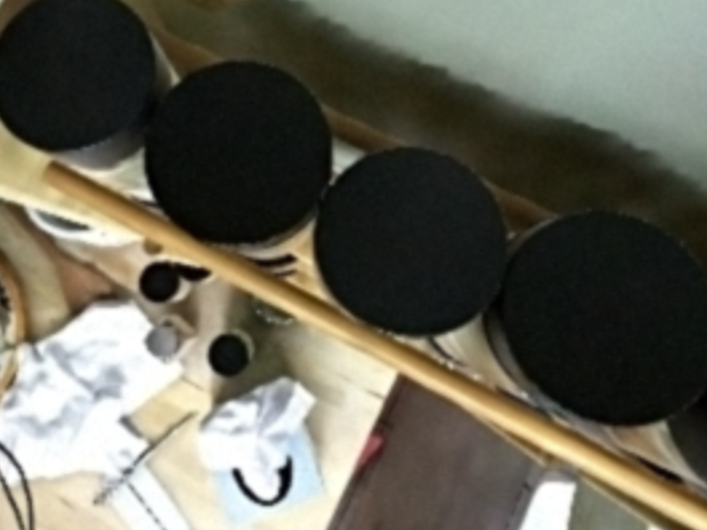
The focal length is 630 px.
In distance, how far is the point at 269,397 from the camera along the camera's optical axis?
2.408 ft

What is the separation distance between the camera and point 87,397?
818 millimetres

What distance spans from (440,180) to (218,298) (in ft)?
2.442

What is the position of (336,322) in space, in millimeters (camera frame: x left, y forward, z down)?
(9, 225, 17)

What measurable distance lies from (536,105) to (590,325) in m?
0.061

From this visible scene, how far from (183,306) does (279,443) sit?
9.90 inches

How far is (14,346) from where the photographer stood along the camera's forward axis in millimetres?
821

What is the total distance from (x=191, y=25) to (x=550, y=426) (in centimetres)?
19.6

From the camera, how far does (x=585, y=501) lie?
0.781 meters

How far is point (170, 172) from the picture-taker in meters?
0.154

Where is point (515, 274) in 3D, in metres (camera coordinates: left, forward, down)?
(-0.036, 0.160, 0.000)

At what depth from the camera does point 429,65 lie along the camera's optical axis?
184 mm

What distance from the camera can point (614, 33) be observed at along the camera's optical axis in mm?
134

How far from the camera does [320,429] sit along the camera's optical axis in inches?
34.57
